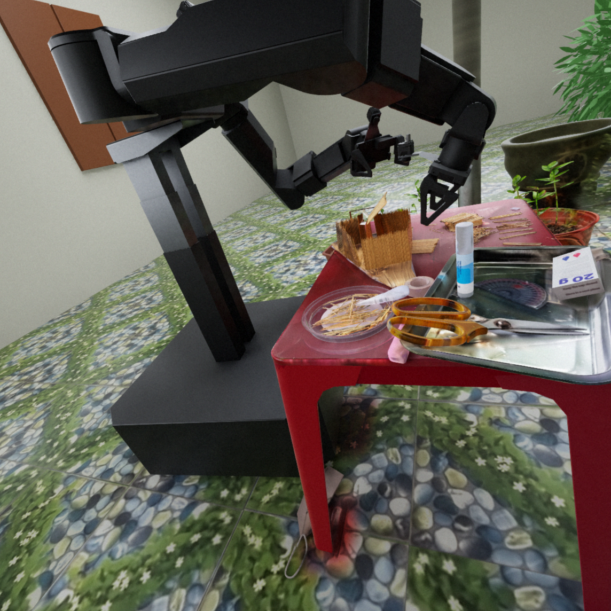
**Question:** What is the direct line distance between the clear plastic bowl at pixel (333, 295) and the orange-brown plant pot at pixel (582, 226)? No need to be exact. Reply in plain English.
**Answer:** The 3D distance between the clear plastic bowl at pixel (333, 295) and the orange-brown plant pot at pixel (582, 226) comes to 121 centimeters.

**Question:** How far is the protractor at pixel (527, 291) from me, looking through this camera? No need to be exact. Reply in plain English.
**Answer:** The camera is separated from the protractor at pixel (527, 291) by 45 centimeters.

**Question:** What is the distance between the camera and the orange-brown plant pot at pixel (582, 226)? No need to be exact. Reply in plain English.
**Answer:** From the look of it, the orange-brown plant pot at pixel (582, 226) is 123 centimeters from the camera.

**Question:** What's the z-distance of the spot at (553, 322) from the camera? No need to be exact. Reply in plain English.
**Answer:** The depth of the spot at (553, 322) is 38 centimeters.

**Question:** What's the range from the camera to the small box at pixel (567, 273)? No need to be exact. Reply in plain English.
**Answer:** The small box at pixel (567, 273) lies at roughly 42 centimeters from the camera.

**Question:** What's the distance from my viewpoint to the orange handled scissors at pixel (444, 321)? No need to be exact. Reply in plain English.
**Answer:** The orange handled scissors at pixel (444, 321) appear at a camera distance of 40 centimeters.

